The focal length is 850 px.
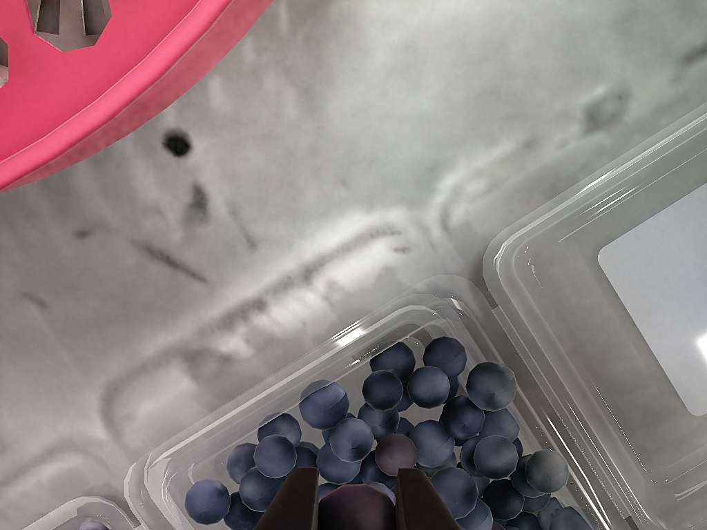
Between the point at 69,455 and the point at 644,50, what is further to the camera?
the point at 69,455

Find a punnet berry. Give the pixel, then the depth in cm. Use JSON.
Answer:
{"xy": [431, 387], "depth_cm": 24.7}

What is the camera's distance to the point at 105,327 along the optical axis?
10.95 inches

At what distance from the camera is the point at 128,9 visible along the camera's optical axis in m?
0.135

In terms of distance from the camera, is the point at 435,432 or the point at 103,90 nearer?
the point at 103,90

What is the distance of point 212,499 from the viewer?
254 mm

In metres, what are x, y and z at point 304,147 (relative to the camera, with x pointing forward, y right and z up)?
(0.266, -0.015, 0.037)

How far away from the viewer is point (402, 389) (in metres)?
0.250

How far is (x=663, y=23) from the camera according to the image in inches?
10.14

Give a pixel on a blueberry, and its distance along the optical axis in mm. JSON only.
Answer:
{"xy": [388, 446], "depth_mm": 252}

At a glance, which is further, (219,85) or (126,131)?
(219,85)

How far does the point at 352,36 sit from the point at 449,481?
5.37 inches

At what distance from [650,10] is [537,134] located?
50 mm

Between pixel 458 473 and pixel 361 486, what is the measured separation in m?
0.145

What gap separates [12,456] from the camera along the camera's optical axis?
0.943 ft

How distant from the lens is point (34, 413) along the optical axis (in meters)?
0.284

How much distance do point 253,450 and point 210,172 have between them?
0.089 m

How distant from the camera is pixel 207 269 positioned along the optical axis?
27.4 cm

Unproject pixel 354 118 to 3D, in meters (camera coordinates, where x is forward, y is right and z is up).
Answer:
(0.264, 0.000, 0.046)
